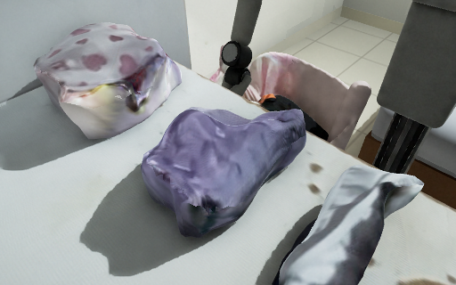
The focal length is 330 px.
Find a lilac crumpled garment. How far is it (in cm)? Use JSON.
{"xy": [198, 182], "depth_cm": 21.5}
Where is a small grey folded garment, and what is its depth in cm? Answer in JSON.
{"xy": [342, 262], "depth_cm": 15.4}
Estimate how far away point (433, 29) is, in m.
0.697
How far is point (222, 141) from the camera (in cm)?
23.8
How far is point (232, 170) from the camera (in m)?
0.227
